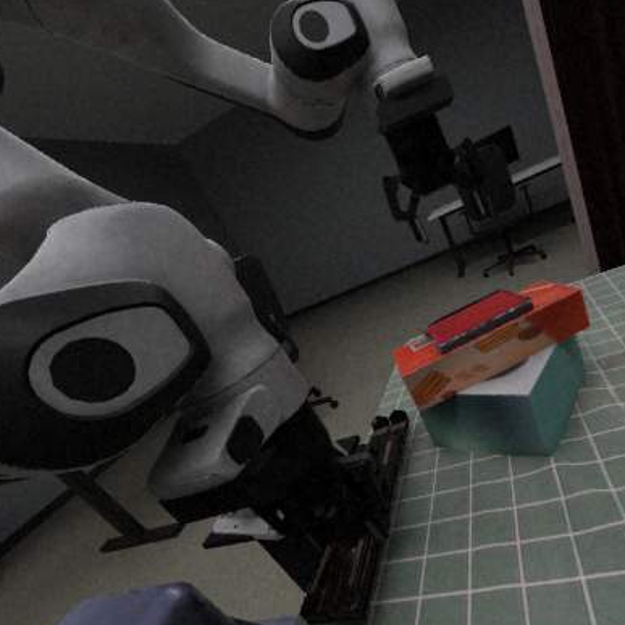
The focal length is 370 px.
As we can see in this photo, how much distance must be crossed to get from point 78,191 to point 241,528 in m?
0.444

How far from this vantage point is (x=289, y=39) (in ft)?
1.566

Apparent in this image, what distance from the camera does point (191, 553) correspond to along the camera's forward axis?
1924 mm

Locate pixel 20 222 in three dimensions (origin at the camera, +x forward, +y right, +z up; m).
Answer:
(0.470, -0.245, 0.073)

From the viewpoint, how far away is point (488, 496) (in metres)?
0.329

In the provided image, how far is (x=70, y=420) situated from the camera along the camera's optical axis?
0.691 feet

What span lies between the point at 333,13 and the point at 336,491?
517 mm

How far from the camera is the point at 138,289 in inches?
9.99

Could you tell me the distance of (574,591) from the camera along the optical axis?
20.3cm

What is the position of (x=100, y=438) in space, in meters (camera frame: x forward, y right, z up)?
(0.220, -0.093, -0.068)

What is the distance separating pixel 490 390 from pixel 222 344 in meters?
0.263

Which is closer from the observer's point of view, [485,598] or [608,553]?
[608,553]

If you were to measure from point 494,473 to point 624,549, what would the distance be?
6.06 inches

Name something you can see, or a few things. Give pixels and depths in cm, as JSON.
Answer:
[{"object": "orange carton box", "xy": [556, 317], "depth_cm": 34.7}, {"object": "black folded stand", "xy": [346, 578], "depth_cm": 30.4}, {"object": "teal product box", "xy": [535, 417], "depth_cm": 30.8}]

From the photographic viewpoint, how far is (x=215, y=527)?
1.897 feet

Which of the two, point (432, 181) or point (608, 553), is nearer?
point (608, 553)

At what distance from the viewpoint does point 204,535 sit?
2004mm

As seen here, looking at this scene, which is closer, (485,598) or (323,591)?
(485,598)
